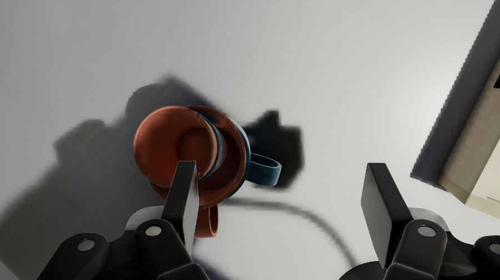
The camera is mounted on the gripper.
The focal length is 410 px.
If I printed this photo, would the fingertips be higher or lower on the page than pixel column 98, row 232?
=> The fingertips are higher in the photo.
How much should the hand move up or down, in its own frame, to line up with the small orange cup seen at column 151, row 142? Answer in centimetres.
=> The up/down offset of the small orange cup seen at column 151, row 142 from the tool axis, in the tool frame, is 1.2 centimetres down.
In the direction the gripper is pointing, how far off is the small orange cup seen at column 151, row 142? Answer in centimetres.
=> The small orange cup seen at column 151, row 142 is 4.7 centimetres ahead.
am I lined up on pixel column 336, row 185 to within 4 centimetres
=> no
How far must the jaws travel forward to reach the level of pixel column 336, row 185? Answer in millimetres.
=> 89 millimetres ahead.
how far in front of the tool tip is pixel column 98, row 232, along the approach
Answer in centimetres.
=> Close to 9.6 centimetres.
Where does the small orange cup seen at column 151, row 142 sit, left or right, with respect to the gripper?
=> That's left.
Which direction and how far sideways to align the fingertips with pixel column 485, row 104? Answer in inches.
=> Best guess: 5.1 inches right.
